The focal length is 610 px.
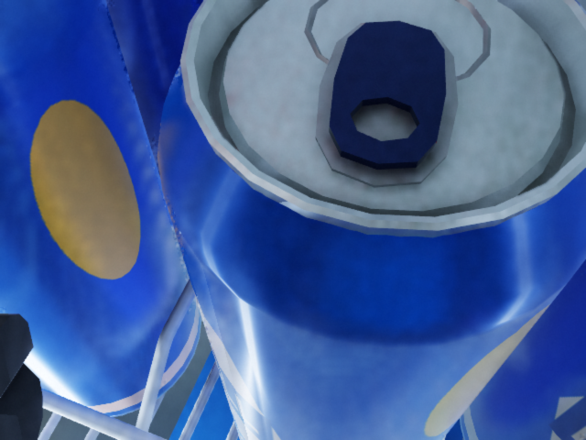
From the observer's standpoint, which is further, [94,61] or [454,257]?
[94,61]

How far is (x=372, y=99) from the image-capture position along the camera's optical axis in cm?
7.6

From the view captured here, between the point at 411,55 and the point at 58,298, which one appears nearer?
the point at 411,55

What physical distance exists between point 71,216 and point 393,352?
0.07 meters

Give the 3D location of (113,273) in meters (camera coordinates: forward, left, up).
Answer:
(0.145, 0.043, -0.013)

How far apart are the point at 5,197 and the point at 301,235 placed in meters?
0.07

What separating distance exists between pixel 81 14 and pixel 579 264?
8.6cm

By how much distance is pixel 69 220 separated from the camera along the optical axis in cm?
12.3

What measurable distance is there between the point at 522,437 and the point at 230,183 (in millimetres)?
128

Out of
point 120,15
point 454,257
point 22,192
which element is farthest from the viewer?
point 120,15

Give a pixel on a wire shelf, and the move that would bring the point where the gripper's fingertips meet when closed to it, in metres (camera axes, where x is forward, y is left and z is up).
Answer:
[212,378], offset (0.153, 0.033, -0.042)

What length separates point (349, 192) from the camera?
71mm

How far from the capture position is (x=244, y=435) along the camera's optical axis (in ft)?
0.54

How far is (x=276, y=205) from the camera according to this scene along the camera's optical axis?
6.8 centimetres

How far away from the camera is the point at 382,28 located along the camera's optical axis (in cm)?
8.2

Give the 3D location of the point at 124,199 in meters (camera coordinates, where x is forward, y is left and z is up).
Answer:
(0.136, 0.037, 0.005)

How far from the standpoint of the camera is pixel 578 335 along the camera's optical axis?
0.12m

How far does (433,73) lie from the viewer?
78mm
